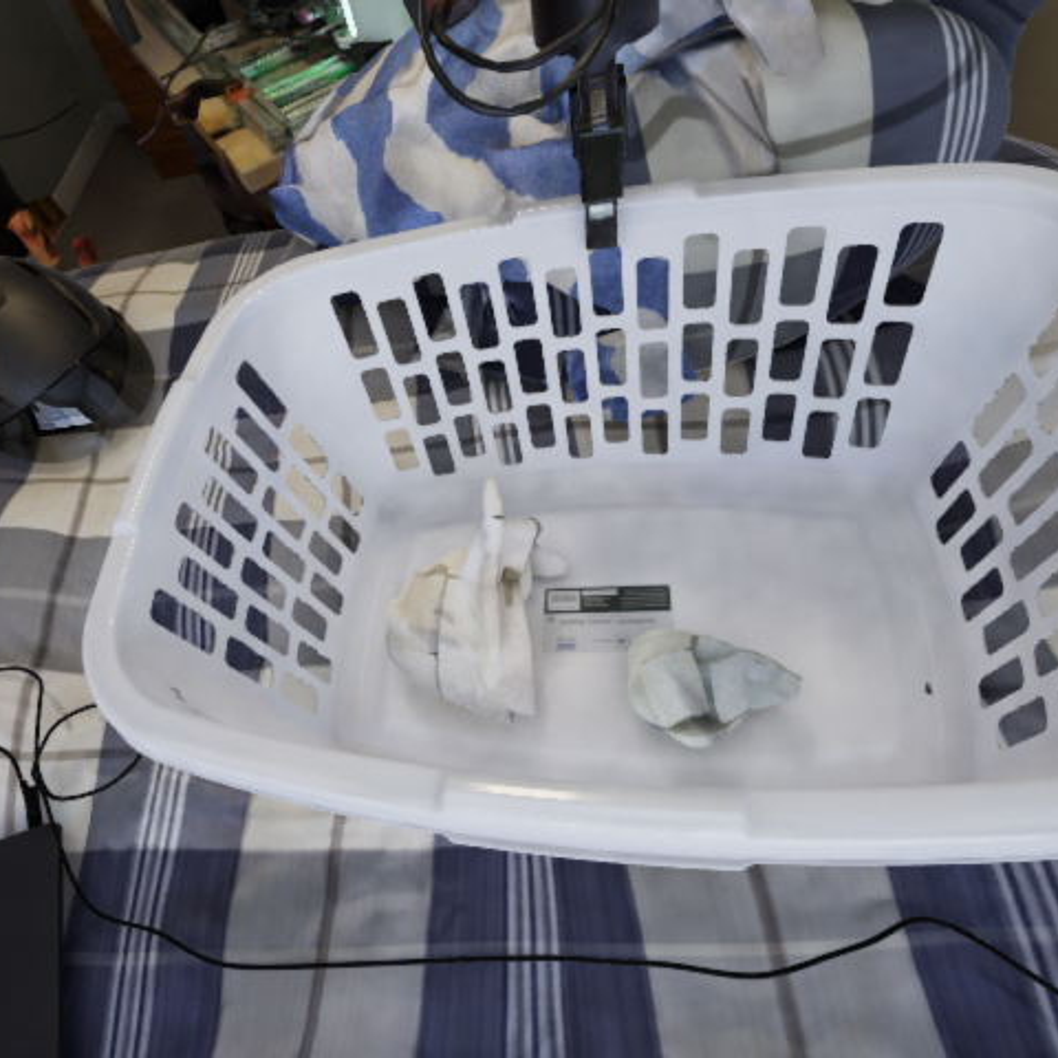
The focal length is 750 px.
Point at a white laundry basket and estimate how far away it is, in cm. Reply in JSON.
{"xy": [699, 521], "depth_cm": 65.0}
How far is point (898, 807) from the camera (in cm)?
28.2
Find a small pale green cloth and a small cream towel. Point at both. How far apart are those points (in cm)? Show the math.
Small pale green cloth: pixel (662, 673), depth ~ 51.8 cm
Small cream towel: pixel (481, 629), depth ~ 55.9 cm
Gap across the image ~ 12.5 cm
Depth gap = 55.9 - 51.8 = 4.1 cm
Distance = sqrt(gap across the image**2 + depth gap**2) = sqrt(12.5**2 + 4.1**2) = 13.2 cm
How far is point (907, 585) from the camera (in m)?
0.579
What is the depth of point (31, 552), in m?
0.804
